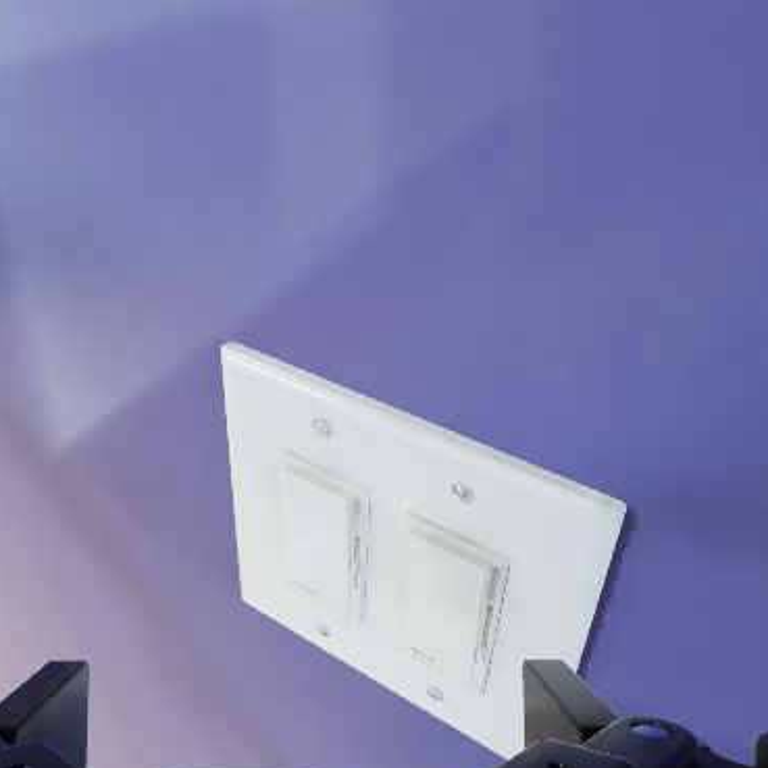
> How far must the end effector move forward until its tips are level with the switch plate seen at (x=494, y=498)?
4.1 cm.
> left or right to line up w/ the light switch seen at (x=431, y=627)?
Right.
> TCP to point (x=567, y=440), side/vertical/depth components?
Right 6.4 cm, up 5.3 cm, forward 2.4 cm.
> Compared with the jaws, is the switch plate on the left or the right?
Right.
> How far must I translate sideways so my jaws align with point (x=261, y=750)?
Left 2.9 cm.
